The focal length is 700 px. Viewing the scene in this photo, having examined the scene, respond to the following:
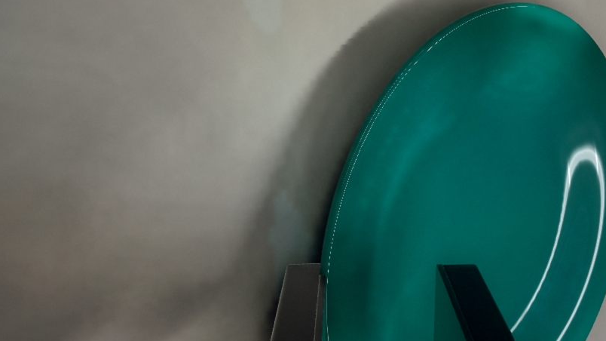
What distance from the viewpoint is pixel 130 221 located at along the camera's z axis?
0.345 ft

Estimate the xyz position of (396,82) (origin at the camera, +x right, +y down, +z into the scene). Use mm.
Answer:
(16, -15, 118)

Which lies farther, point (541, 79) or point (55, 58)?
point (541, 79)

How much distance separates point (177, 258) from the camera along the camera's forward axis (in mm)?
111

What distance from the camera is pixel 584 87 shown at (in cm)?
15.6

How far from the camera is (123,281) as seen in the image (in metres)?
0.106

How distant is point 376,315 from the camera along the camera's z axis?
129mm

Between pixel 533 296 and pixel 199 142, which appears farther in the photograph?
pixel 533 296

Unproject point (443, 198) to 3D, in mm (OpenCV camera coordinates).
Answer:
(29, 6, 141)

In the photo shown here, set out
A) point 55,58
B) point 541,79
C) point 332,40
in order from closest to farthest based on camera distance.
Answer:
point 55,58
point 332,40
point 541,79

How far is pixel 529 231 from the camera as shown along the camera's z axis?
6.36 inches

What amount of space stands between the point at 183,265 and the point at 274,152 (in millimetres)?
24

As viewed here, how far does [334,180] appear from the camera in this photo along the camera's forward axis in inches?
5.03

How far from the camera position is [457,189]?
0.143 m

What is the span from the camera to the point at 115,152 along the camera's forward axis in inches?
4.01

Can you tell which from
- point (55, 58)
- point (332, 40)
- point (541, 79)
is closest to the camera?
point (55, 58)

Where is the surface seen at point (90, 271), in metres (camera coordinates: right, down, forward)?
(-0.031, 0.015, 0.103)

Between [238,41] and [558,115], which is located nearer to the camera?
[238,41]

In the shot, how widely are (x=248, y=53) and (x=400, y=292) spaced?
57 millimetres

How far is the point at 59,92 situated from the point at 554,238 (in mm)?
122

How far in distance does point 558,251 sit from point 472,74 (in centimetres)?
6.1

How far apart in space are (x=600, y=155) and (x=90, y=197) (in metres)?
0.121

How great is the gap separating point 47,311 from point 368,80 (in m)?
0.067
